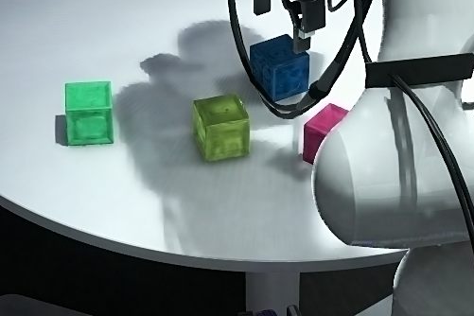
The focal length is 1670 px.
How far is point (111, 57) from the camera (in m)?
2.11
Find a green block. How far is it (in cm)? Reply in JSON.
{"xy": [96, 118], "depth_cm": 194.5}
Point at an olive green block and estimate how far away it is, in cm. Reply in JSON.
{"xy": [222, 126], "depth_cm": 192.1}
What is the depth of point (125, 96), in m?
2.05
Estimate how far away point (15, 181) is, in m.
1.91
